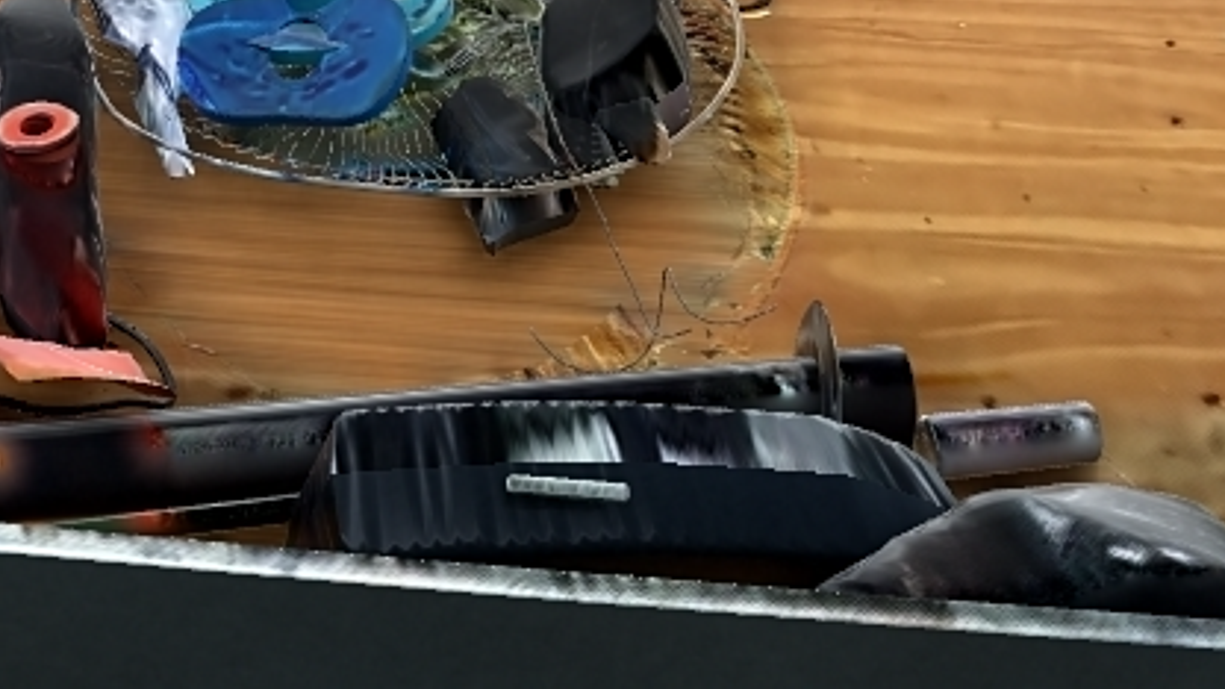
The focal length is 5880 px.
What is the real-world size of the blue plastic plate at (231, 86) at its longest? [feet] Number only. 0.4
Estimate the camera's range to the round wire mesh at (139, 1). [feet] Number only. 10.3
